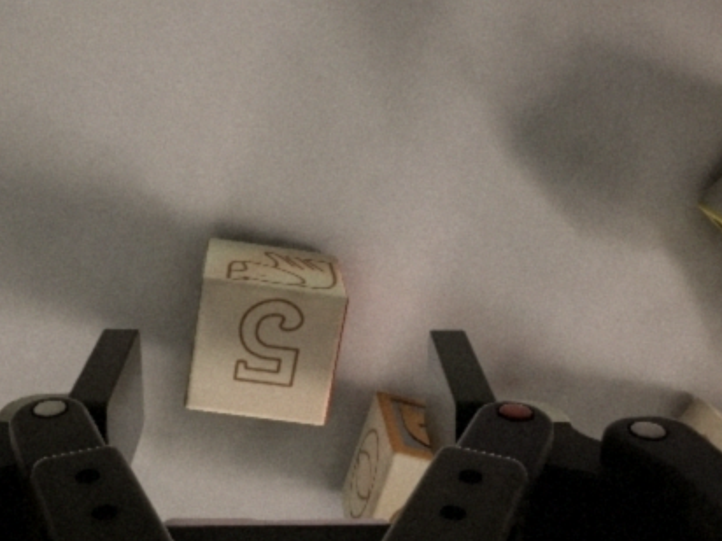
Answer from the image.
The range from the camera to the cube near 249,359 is 19.6cm.
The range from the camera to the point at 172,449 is 23.5cm.
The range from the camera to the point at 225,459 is 23.7cm.
